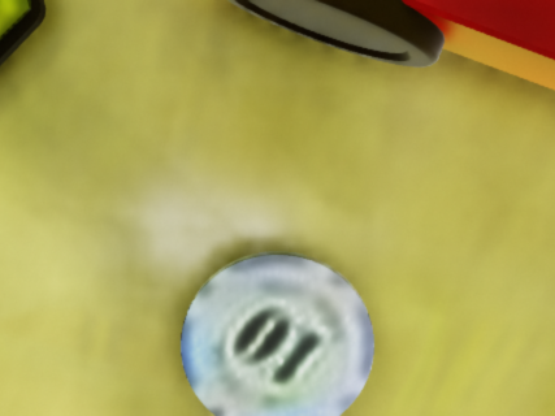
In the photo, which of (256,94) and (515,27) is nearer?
(515,27)

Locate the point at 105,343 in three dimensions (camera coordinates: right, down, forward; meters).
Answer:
(-0.036, 0.029, 0.122)

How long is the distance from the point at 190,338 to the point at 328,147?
1.89 inches

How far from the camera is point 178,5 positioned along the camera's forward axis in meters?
0.110

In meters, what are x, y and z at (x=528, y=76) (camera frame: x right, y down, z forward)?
(0.041, -0.021, 0.091)

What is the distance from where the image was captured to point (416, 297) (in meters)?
0.119

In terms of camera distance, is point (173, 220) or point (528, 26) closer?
point (528, 26)

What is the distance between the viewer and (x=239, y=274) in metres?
0.115

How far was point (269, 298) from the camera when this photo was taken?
11.6 centimetres

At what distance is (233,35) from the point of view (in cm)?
11.1

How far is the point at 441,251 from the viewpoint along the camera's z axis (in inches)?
4.61

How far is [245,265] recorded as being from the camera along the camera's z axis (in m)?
0.114

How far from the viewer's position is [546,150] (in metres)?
0.113

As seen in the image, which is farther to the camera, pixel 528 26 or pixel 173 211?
pixel 173 211

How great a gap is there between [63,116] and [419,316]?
0.083 metres

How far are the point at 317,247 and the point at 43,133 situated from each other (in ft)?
0.195

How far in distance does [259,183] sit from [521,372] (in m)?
0.070
